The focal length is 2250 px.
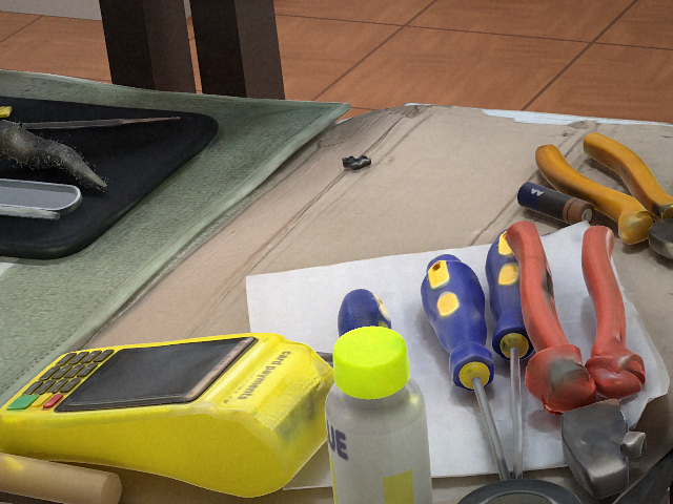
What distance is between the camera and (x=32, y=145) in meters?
1.486

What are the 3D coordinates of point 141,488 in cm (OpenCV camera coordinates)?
(-9.7, 11.8, 111.9)

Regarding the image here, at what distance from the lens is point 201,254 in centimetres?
136.9

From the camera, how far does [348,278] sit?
1282 mm

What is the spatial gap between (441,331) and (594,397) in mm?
105

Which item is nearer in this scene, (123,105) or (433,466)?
(433,466)

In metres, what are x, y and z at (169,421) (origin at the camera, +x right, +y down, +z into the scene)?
(-0.080, 0.081, 1.076)

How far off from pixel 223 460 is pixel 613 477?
185mm

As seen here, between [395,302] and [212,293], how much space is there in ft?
0.371

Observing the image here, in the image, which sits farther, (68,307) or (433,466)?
(68,307)

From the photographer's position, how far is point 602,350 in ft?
3.695

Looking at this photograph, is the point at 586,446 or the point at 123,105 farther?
the point at 123,105

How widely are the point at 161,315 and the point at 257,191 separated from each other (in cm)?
18.6

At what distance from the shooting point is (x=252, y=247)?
1343mm

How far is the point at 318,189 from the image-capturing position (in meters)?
1.402

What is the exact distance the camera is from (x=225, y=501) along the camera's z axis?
1.099 meters

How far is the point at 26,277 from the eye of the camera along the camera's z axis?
1.369 metres
